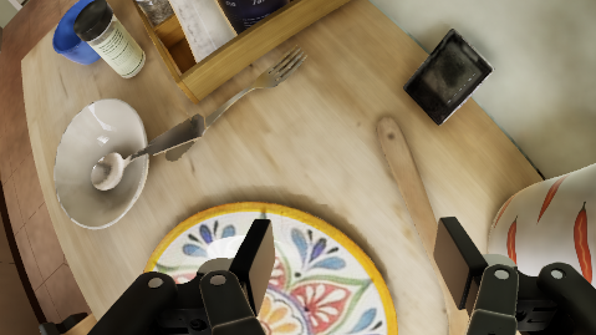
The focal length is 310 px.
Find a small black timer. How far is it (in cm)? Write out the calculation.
Position in the image: (436, 97)
Endpoints: (427, 57), (468, 98)
Span in pixels = √((468 - 427)² + (98 - 57)²) = 58 px
True span ≈ 6.0 cm
Depth = focal length × true span / span in pixels = 310 × 6.0 / 58 = 32.1 cm
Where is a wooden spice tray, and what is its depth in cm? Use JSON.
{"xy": [238, 55], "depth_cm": 32.5}
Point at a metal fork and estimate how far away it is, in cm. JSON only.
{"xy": [263, 82], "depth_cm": 34.2}
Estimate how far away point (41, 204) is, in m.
1.077
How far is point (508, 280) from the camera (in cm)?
7.2
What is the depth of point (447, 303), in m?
0.262
